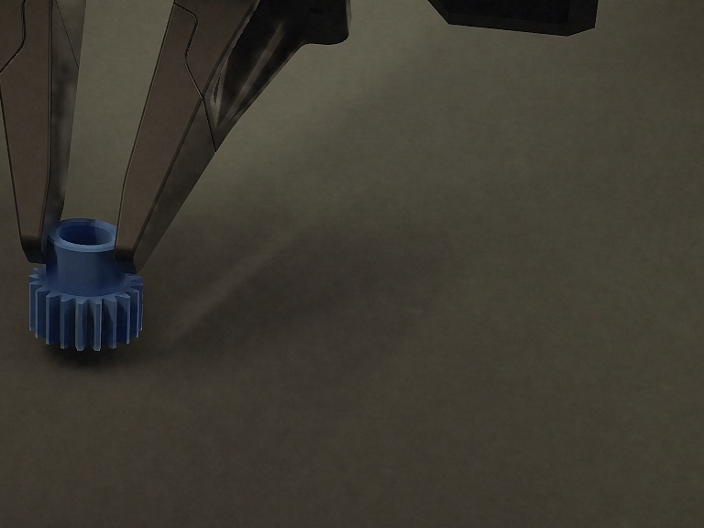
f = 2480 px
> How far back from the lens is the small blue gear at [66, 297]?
48 centimeters
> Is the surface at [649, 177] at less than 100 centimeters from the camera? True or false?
True
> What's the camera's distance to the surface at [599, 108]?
63 centimeters
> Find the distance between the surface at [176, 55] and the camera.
48 centimeters
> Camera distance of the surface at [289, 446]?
47 centimeters
